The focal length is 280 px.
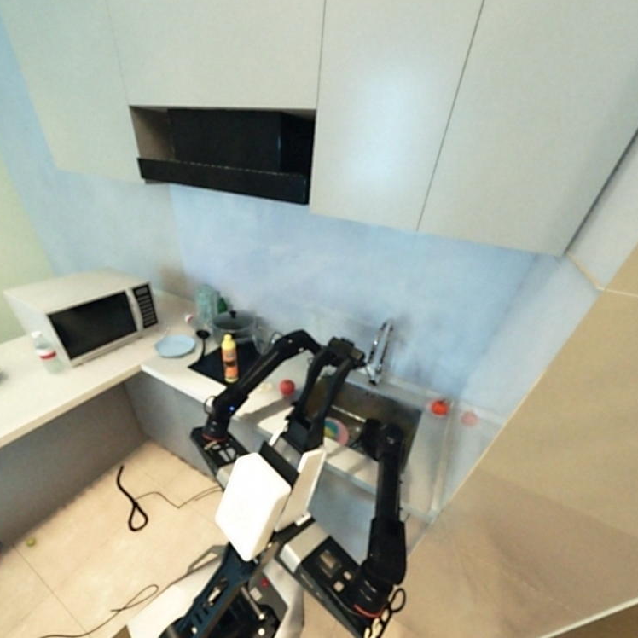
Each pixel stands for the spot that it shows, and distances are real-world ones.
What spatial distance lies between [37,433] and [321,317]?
1.51 metres

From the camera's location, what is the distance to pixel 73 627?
3.037 ft

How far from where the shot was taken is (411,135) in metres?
0.76

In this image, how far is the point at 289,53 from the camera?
0.83 m

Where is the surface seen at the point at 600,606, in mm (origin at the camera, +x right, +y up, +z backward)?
(703, -731, -632)

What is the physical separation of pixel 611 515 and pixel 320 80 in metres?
1.18

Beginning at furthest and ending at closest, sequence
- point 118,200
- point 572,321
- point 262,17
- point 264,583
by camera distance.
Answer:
point 118,200 > point 264,583 > point 262,17 > point 572,321

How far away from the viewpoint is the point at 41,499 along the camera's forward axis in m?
1.25

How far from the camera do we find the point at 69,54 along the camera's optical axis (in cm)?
115.8

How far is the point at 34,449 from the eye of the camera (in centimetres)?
120.1

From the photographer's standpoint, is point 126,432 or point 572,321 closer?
point 572,321

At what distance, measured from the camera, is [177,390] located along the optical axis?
129.0 centimetres

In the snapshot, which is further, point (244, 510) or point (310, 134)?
point (310, 134)

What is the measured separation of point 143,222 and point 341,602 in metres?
2.11

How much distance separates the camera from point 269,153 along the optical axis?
3.229ft

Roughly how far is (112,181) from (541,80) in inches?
82.07

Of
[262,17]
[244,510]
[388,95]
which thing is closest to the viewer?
[244,510]

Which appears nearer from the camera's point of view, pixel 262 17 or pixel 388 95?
pixel 388 95

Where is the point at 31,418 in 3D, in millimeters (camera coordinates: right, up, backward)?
(-1103, -393, -949)

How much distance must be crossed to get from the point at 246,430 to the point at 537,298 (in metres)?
1.10

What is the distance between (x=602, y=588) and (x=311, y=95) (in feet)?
4.63

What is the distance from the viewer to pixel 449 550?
79.7 cm

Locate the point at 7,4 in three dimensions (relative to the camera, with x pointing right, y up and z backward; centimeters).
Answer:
(-118.1, 113.7, -121.3)
